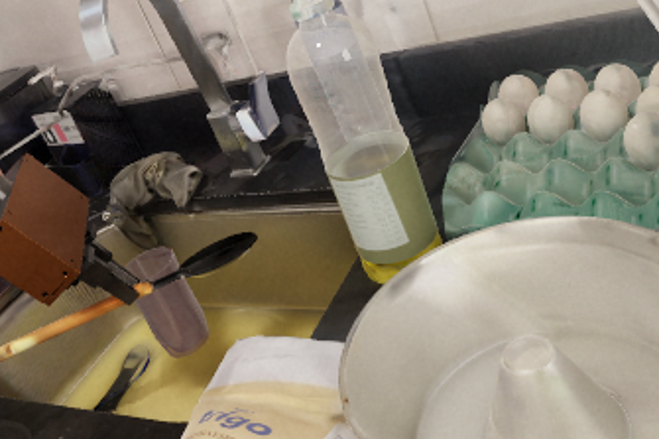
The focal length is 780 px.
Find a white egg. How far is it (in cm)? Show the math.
Location: (500, 115)
Edge pixels: (486, 132), (519, 107)
Size in pixels = sqrt((519 - 486)**2 + (132 - 107)**2) = 41 px
True size ~ 3.9 cm
Depth = focal length * true size / size in pixels = 780 * 3.9 / 41 = 74.2 cm
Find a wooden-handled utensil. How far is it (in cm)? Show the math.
Location: (223, 249)
Edge pixels: (139, 295), (257, 236)
Size in pixels = sqrt((257 - 139)**2 + (295 - 236)**2) = 132 px
True size ~ 13.0 cm
Depth = focal length * true size / size in pixels = 780 * 13.0 / 132 = 76.8 cm
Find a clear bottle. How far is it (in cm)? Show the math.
Location: (351, 91)
Edge pixels: (314, 133), (393, 103)
Size in pixels = sqrt((393 - 314)**2 + (133 - 103)**2) = 85 px
True size ~ 6.5 cm
Depth = focal length * true size / size in pixels = 780 * 6.5 / 85 = 59.6 cm
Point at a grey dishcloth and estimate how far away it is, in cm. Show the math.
Location: (148, 176)
Edge pixels: (122, 234), (174, 153)
Size in pixels = sqrt((174 - 122)**2 + (234 - 153)**2) = 96 px
True size ~ 12.5 cm
Depth = focal length * true size / size in pixels = 780 * 12.5 / 96 = 101.6 cm
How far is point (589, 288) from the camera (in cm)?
51.4
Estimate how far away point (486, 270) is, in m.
0.536
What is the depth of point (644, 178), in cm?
62.0
